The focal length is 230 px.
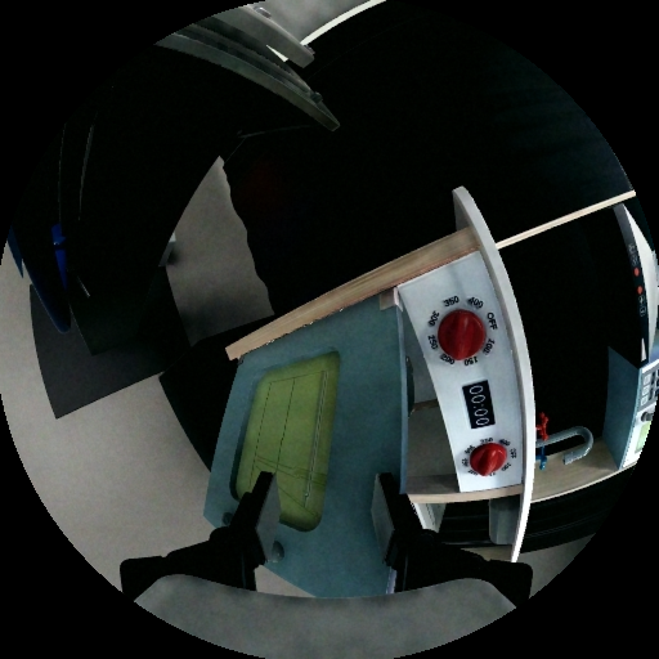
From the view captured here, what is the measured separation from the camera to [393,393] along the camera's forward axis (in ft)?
0.459

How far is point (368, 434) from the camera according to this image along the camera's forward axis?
13.5 cm

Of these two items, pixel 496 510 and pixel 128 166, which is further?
pixel 496 510

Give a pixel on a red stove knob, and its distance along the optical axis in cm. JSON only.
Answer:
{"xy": [482, 457], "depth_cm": 16.4}

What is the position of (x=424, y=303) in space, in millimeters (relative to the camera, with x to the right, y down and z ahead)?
(77, -21, 176)

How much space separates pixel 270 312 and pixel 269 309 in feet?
0.043

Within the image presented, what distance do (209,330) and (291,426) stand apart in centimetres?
69.2

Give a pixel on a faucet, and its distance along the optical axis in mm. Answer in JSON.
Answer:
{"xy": [551, 440], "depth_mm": 260}

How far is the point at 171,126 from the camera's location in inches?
3.68

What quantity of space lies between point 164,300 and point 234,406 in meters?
0.595

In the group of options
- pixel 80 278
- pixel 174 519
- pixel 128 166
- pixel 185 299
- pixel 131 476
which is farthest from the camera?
pixel 185 299

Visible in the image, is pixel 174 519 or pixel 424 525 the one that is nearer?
pixel 424 525

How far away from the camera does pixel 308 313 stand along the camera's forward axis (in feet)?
0.783

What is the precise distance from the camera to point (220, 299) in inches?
32.70

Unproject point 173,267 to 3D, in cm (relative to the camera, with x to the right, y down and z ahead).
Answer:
(-57.5, -22.9, 69.4)

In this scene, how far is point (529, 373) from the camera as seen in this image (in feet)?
0.411

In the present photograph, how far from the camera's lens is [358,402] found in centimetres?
15.4

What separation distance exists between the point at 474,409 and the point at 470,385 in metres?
0.026

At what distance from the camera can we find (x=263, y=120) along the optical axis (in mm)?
122
